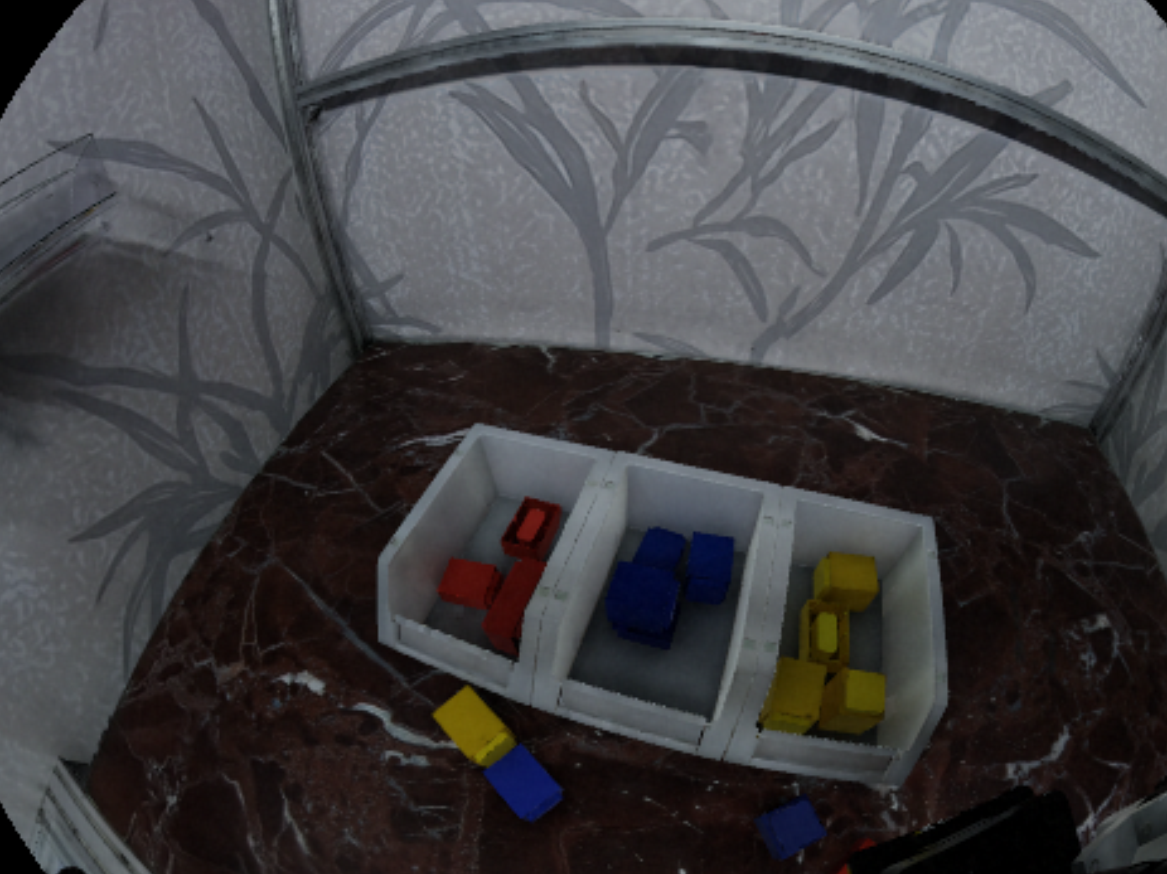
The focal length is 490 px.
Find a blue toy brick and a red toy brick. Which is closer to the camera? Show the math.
Blue toy brick: at (651, 605), depth ≈ 29.6 cm
Red toy brick: at (467, 580), depth ≈ 34.7 cm
Depths: 29.6 < 34.7
Closer to the camera: blue toy brick
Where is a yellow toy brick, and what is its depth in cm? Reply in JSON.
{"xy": [830, 648], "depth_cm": 29.2}
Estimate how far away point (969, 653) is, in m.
0.296
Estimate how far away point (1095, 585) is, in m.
0.315
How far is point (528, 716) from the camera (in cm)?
29.2
